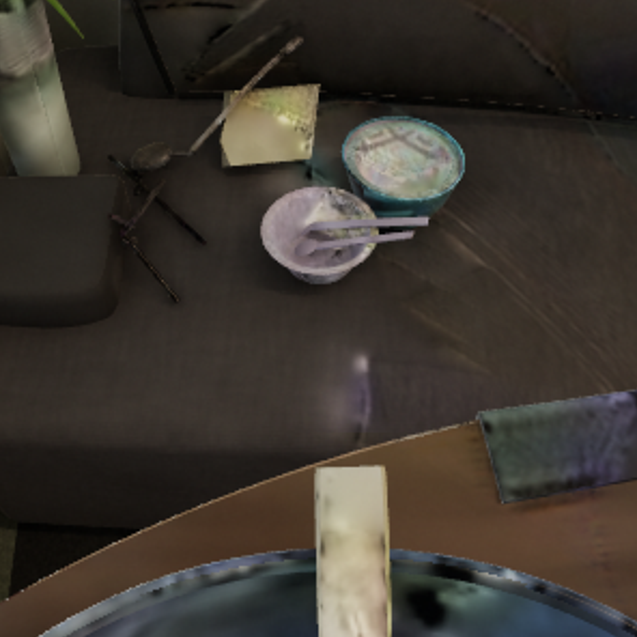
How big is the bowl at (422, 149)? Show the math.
Actual size ≈ 15.7 cm
Edge pixels: (346, 160), (460, 160)
Apparent size = 460 − 346 = 114 px
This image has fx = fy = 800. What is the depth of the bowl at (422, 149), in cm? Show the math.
Depth = focal length × actual size ÷ apparent size = 800 × 15.7 ÷ 114 = 110.2 cm
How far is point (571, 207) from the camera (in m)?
1.177
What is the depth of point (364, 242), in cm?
102.6
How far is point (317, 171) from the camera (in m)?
1.184
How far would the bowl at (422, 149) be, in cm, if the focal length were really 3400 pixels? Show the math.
Depth = focal length × actual size ÷ apparent size = 3400 × 15.7 ÷ 114 = 468.2 cm
